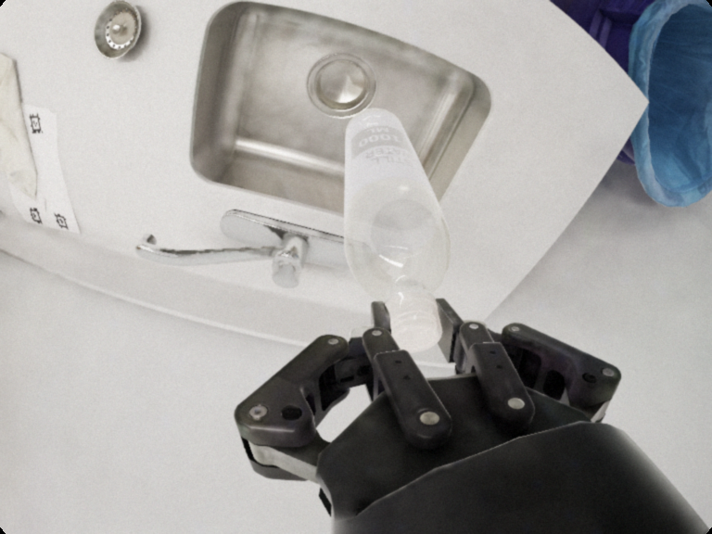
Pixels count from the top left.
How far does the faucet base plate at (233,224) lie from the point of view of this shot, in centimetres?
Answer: 44.6 cm
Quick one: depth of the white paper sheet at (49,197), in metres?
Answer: 0.383 m
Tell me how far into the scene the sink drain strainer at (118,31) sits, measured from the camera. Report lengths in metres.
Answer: 0.214 m
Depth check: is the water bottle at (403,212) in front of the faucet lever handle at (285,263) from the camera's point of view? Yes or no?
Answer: yes
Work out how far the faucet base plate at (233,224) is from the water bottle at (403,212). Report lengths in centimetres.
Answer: 35.2 cm
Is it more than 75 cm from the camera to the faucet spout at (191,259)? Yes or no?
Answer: no
